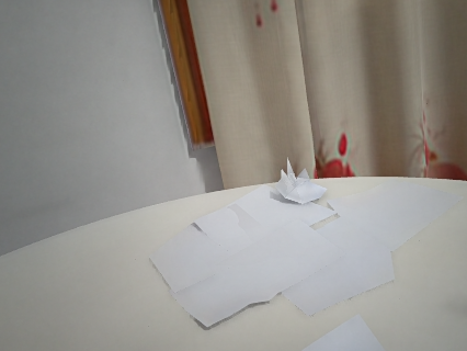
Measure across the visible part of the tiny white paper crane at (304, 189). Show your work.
True size ≈ 4.9 cm
Edges: (281, 175), (319, 198)
Size in the image = sqrt((319 - 281)^2 + (198 - 175)^2) = 44 px
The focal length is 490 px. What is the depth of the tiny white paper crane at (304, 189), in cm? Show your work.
Distance = focal length * true size / size in the image = 490 * 4.9 / 44 = 54.6 cm
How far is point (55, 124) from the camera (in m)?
0.816
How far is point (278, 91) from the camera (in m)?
0.765
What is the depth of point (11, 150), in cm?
80.9
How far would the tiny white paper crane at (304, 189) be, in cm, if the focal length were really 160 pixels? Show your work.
Distance = focal length * true size / size in the image = 160 * 4.9 / 44 = 17.8 cm
